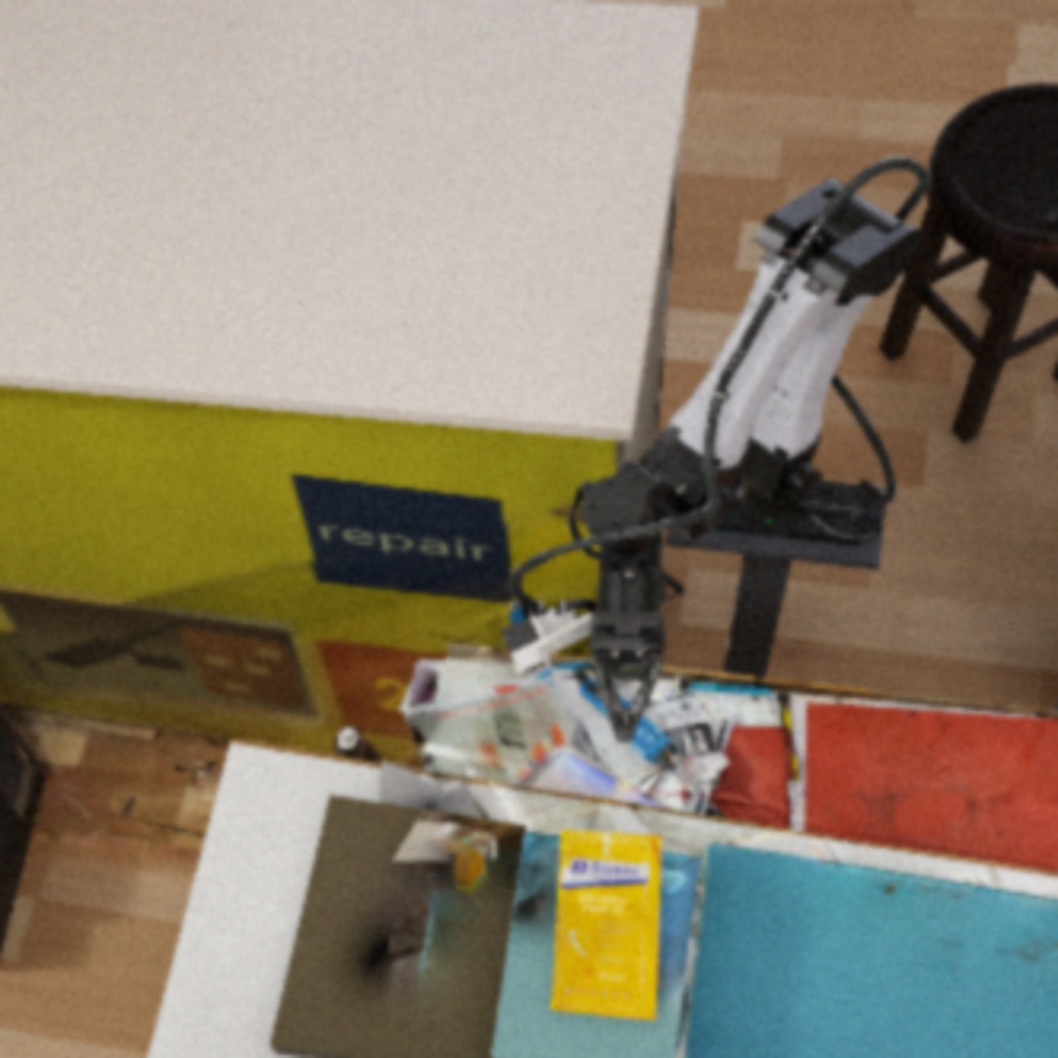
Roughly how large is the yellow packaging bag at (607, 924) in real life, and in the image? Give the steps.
Physical span ≈ 16.9 cm
Edge pixels: (603, 1015), (612, 832)
Span in the image = √((612 - 603)² + (1015 - 832)²) = 183 px
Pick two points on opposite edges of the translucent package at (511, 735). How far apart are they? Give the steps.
Physical span ≈ 16.3 cm
Edge pixels: (420, 759), (573, 719)
Span in the image = √((573 - 420)² + (759 - 719)²) = 158 px
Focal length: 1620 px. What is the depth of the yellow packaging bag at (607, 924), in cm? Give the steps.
Depth = focal length · physical span / span in the image = 1620 · 16.9 / 183 = 149.6 cm
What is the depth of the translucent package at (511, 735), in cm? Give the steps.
Depth = focal length · physical span / span in the image = 1620 · 16.3 / 158 = 167.1 cm
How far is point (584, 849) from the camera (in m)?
1.465
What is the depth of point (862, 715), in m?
1.641
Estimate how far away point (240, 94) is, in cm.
184.2
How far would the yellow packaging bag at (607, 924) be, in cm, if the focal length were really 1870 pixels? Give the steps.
Depth = focal length · physical span / span in the image = 1870 · 16.9 / 183 = 172.7 cm
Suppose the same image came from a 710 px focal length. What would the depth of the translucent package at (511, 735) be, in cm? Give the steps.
Depth = focal length · physical span / span in the image = 710 · 16.3 / 158 = 73.2 cm
